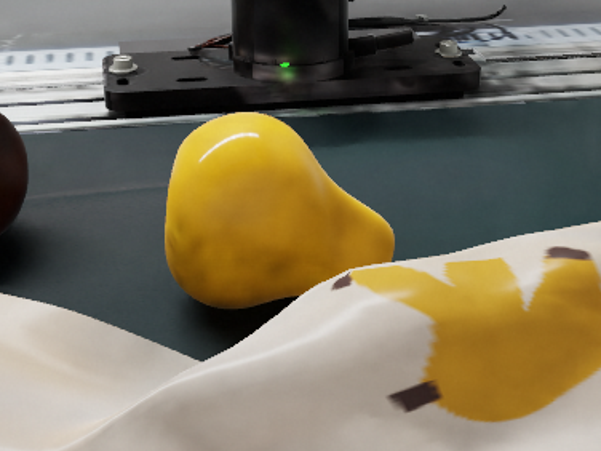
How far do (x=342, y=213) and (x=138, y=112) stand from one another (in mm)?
228

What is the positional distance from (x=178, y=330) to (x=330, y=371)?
0.642 feet

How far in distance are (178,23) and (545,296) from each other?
0.555 meters

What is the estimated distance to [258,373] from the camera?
7.89 inches

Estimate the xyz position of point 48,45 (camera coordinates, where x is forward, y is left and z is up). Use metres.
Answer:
(0.694, 0.150, 0.107)

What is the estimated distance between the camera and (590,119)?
0.578 m

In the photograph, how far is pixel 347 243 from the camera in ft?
1.285

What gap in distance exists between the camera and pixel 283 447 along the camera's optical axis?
199 millimetres

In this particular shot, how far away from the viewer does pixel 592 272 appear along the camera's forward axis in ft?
0.728

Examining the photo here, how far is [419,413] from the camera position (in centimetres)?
20.3

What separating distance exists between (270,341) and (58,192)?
311mm

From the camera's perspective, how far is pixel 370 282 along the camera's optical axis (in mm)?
217

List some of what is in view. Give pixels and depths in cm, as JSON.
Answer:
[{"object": "yellow fruit", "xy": [240, 231], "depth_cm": 36.9}]

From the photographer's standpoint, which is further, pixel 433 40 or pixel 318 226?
pixel 433 40

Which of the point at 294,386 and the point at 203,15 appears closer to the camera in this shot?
the point at 294,386

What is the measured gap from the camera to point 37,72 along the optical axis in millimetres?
645

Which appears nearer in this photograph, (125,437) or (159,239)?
(125,437)

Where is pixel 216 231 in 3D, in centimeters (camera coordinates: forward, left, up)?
(36.9, 2.7, -0.2)
